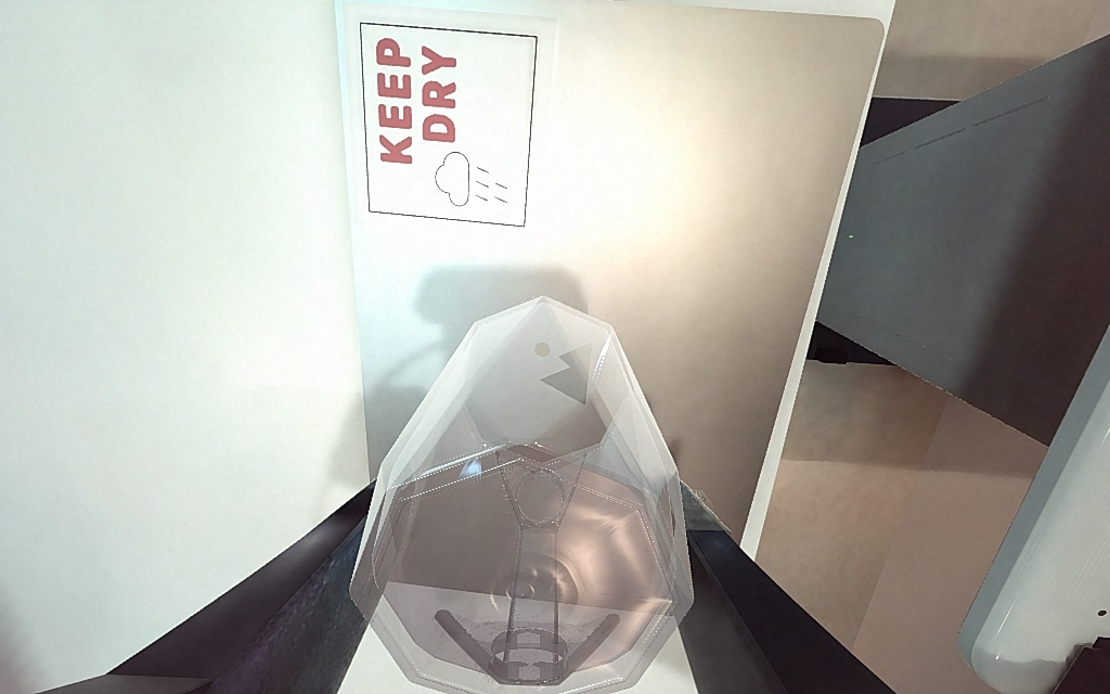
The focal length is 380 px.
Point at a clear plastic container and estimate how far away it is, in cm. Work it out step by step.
Position in the image: (526, 536)
Endpoints: (372, 495), (680, 495)
Size in pixels = 680 - 372 = 308 px
Actual size: about 5.7 cm
Depth = focal length * actual size / size in pixels = 380 * 5.7 / 308 = 7.0 cm
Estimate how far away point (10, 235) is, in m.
0.218
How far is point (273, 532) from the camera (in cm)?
27.1
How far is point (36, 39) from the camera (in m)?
0.188
